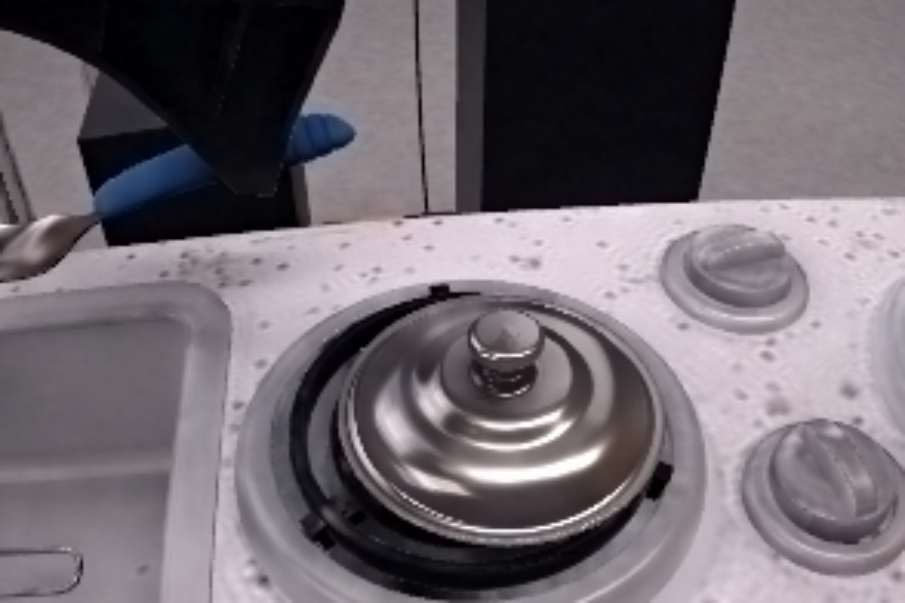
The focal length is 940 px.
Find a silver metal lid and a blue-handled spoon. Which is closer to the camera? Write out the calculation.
Silver metal lid: at (423, 398), depth ≈ 24.0 cm
Blue-handled spoon: at (26, 241), depth ≈ 27.7 cm
Comparison: 24.0 < 27.7
Closer: silver metal lid
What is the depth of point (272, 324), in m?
0.302
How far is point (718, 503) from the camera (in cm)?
26.0
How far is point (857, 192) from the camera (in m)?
1.437
